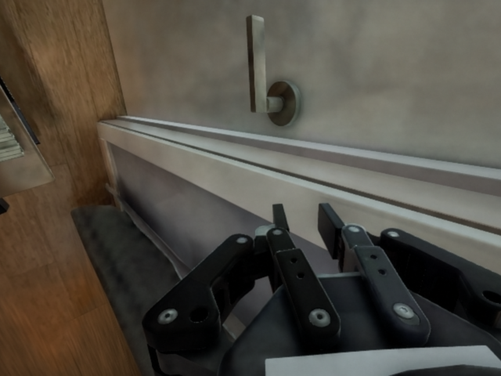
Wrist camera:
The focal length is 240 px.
In the wrist camera image, pointing straight at the spot at pixel (329, 150) requires the gripper to move up.
To grasp the spot at pixel (221, 206), the jaws have to slide left.
Relative to the jaws, the side-to-side position of the spot at pixel (251, 208) is 1.5 in to the left.
Looking down the gripper's axis, the fingertips are behind the spot at pixel (251, 208) by 5.1 in.
The spot at pixel (329, 150) lies to the gripper's right.
The distance between the lens and the spot at pixel (329, 150) is 11.9 in.
Counting only the direction the gripper points, the spot at pixel (221, 206) is ahead of the jaw tips by 9.3 in.
